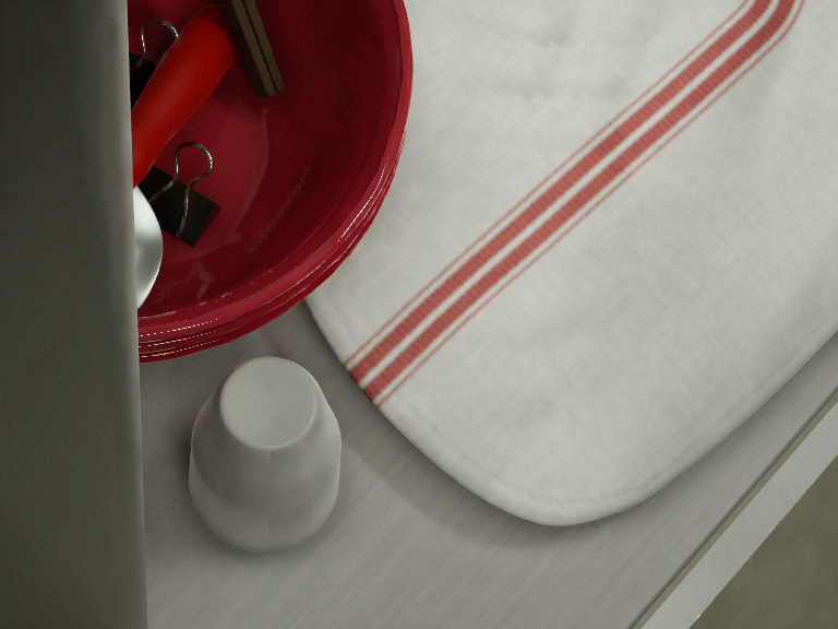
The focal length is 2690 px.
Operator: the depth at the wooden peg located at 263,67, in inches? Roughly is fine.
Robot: 30
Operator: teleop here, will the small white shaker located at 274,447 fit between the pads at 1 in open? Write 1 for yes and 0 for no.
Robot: 0
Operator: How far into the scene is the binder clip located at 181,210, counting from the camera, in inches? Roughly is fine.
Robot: 30
